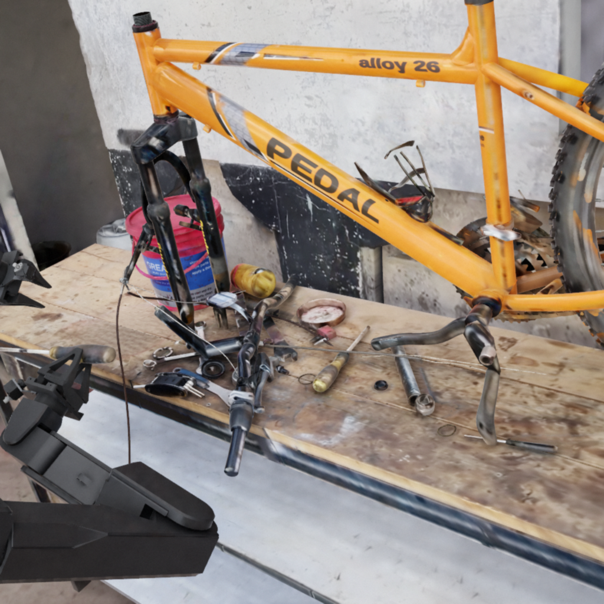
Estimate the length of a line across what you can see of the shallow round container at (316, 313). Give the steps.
Physical size ≈ 9.9 cm
Endpoints: (297, 316), (345, 310)
Size in the image = sqrt((345 - 297)^2 + (316 - 310)^2) = 48 px
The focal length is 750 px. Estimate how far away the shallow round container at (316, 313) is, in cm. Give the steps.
Depth = focal length * physical size / size in the image = 750 * 9.9 / 48 = 154.7 cm
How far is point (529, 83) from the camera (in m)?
0.899
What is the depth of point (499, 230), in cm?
103.7
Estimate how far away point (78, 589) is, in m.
2.214
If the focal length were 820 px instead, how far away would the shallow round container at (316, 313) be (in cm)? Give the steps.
Depth = focal length * physical size / size in the image = 820 * 9.9 / 48 = 169.1 cm
